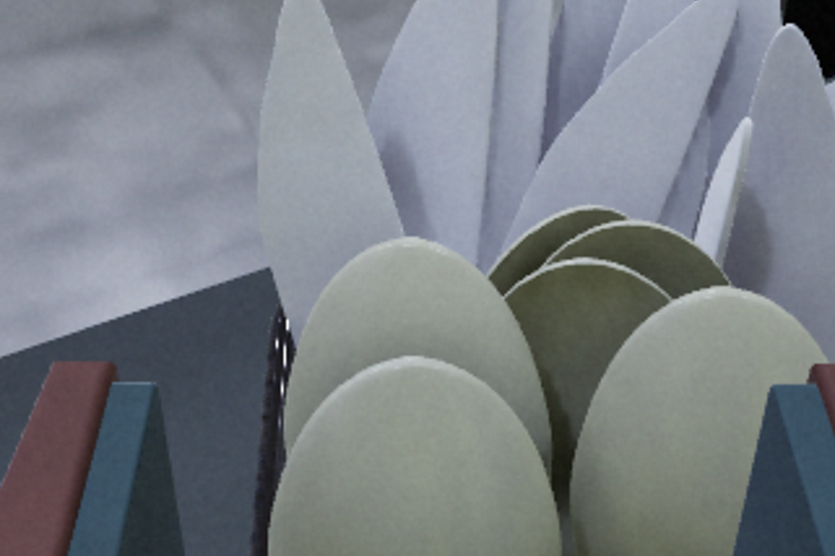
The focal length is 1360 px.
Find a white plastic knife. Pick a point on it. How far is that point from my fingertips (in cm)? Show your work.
Where the fingertips would meet: at (460, 469), depth ≈ 9.8 cm
White plastic knife: at (326, 183), depth ≈ 19.1 cm
Forward = object depth - fingertip depth = 19.1 - 9.8 = 9.3 cm
Right of the fingertips ≈ -1.6 cm
Down from the fingertips ≈ -2.6 cm
Straight-line distance = √(forward² + right² + down²) = √(9.3² + (-1.6)² + (-2.6)²) = 9.8 cm
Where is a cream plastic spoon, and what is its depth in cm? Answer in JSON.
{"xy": [448, 546], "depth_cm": 14.4}
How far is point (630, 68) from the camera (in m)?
0.196
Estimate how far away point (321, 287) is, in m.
0.200
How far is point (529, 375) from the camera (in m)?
0.159
